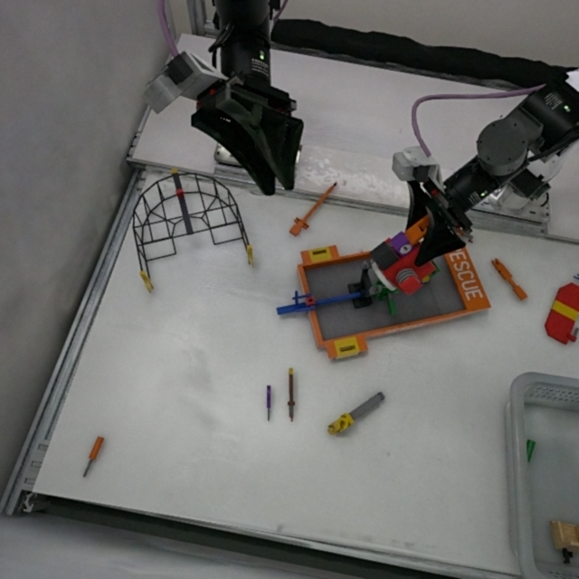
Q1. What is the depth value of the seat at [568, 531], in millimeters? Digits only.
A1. 782

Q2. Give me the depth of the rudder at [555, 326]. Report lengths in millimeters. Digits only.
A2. 941

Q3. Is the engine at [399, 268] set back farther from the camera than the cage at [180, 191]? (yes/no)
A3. no

